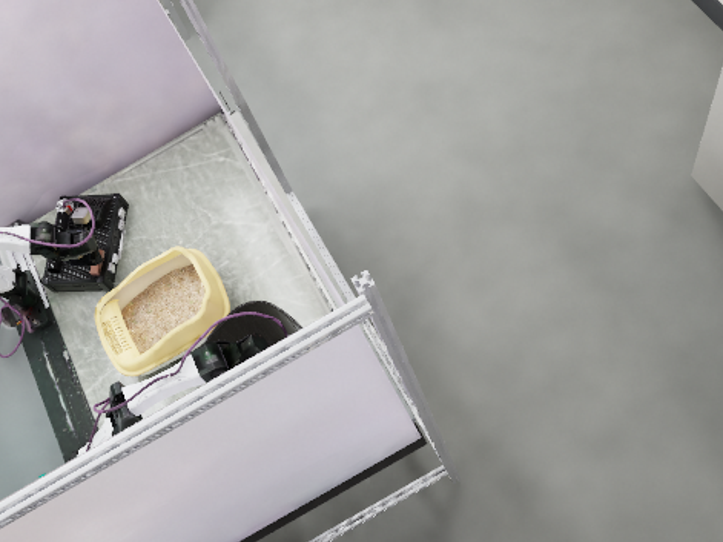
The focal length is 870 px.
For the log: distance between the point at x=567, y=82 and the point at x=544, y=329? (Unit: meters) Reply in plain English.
I get 1.03 m.
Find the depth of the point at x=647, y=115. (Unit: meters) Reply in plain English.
Its depth is about 3.33 m.
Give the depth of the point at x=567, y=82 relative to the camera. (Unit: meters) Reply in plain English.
I'd say 3.45 m.
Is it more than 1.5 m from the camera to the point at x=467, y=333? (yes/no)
Yes.
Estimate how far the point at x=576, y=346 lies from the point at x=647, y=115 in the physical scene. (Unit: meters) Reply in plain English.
They're about 0.95 m apart.
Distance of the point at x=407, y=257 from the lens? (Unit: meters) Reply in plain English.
3.27 m or so.
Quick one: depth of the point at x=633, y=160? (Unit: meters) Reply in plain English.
3.26 m.
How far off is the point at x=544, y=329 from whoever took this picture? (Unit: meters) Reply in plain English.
Maybe 3.06 m.
